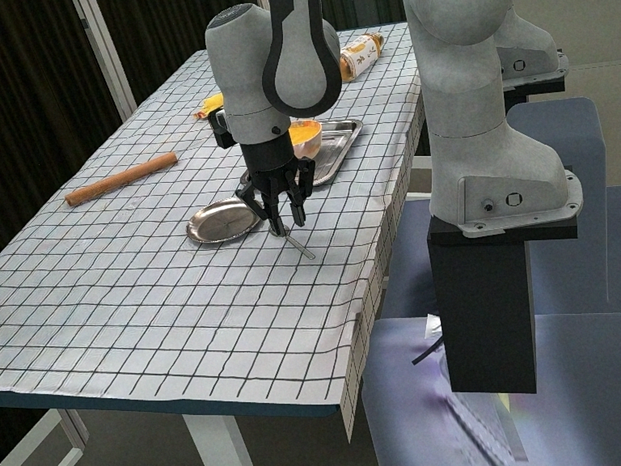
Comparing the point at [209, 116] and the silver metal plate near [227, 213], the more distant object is the point at [209, 116].
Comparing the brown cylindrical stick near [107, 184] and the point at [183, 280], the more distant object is the brown cylindrical stick near [107, 184].
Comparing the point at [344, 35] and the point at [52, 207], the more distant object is the point at [344, 35].
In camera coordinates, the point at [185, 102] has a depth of 184 centimetres.
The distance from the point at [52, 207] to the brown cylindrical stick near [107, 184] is 12 centimetres.
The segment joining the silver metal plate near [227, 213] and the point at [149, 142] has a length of 45 centimetres.
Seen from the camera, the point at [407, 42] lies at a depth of 184 centimetres.
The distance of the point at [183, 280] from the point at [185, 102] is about 80 centimetres.
